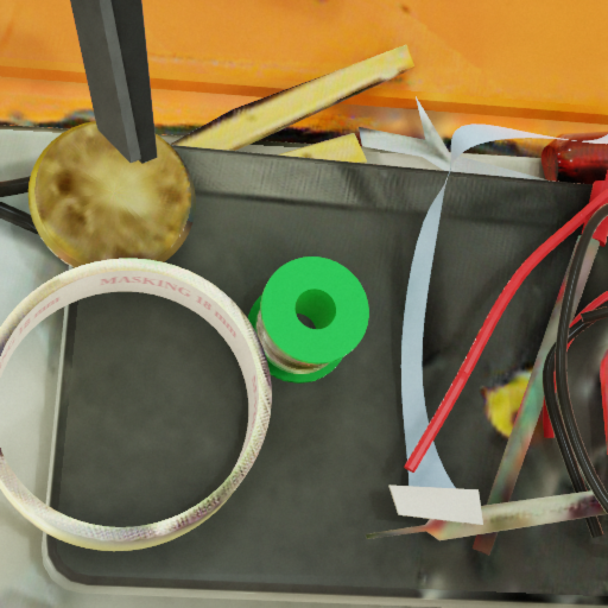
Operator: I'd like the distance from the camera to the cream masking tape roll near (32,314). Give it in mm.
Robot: 441 millimetres
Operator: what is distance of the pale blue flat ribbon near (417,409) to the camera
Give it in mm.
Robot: 464 millimetres
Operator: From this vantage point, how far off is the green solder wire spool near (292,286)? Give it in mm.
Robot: 445 millimetres
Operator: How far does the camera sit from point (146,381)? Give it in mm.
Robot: 458 millimetres
